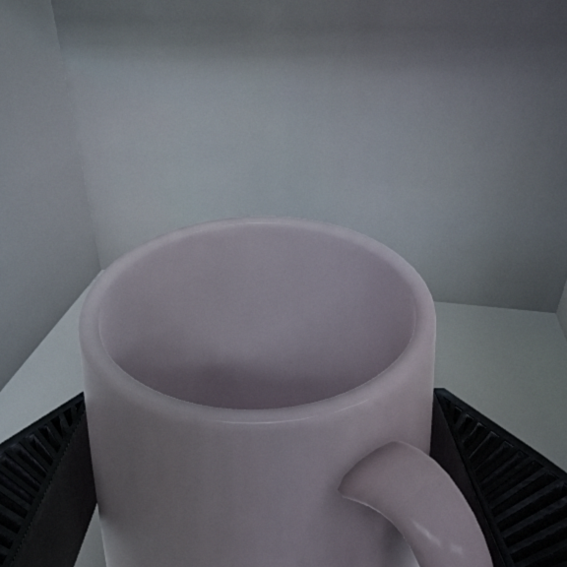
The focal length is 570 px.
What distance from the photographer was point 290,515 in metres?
0.099

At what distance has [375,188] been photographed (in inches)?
11.29

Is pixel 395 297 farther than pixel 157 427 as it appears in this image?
Yes

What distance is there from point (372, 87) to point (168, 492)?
0.214 meters

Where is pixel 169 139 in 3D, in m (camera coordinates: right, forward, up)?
(-0.058, 0.290, 0.074)

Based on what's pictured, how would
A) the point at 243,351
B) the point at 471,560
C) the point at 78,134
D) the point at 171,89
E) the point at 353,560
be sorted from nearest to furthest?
the point at 471,560 < the point at 353,560 < the point at 243,351 < the point at 171,89 < the point at 78,134

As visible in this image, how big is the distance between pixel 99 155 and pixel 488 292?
0.220m

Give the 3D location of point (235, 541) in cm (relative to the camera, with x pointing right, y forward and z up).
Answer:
(-0.8, 10.1, -4.5)

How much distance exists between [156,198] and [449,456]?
9.02 inches

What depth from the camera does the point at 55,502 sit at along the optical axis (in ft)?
0.374

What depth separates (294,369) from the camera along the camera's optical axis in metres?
0.178

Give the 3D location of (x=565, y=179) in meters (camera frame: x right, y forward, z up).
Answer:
(0.132, 0.269, 0.049)

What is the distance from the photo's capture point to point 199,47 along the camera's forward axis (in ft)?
0.865

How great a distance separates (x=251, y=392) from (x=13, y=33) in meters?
0.181

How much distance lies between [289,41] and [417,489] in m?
0.218

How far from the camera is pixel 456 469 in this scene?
12.0cm

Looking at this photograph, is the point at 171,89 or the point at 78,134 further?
the point at 78,134

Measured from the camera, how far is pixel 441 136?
268 mm

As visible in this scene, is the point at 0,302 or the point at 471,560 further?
the point at 0,302

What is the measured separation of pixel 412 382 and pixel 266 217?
0.208 ft

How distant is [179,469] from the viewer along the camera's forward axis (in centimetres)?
9.6

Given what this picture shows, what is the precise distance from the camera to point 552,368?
26.9 centimetres

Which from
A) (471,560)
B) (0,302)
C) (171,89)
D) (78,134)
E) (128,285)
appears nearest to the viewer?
(471,560)
